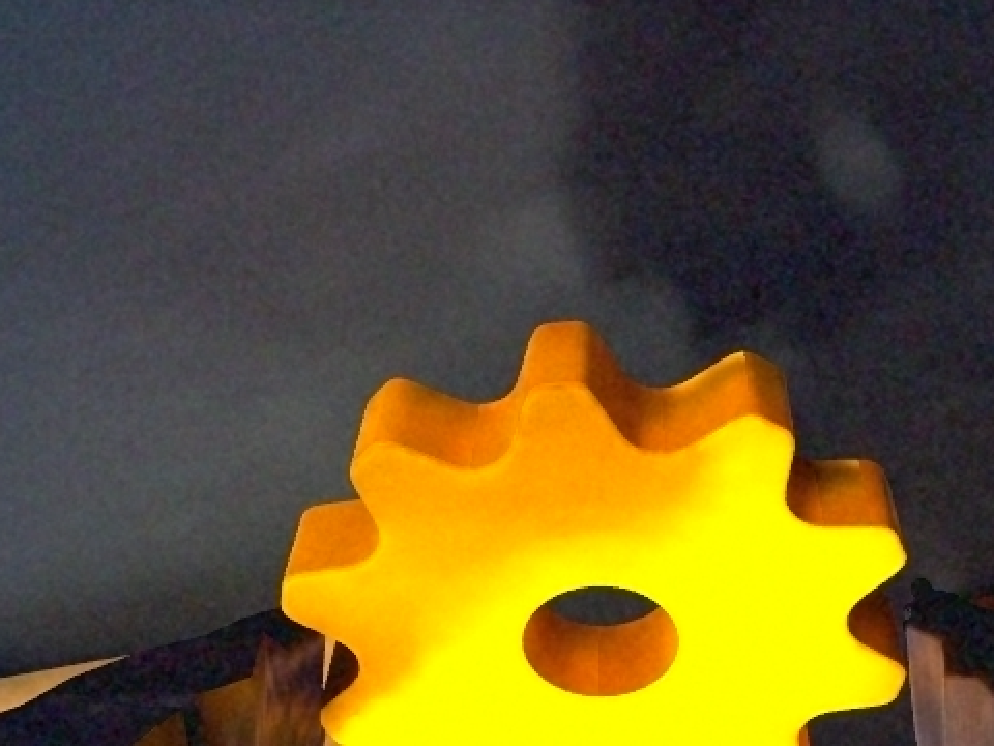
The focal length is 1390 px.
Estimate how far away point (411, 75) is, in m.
0.145
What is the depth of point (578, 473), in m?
0.108
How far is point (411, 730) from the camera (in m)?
0.124
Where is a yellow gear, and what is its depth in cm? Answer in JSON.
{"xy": [707, 543], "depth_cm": 11.2}
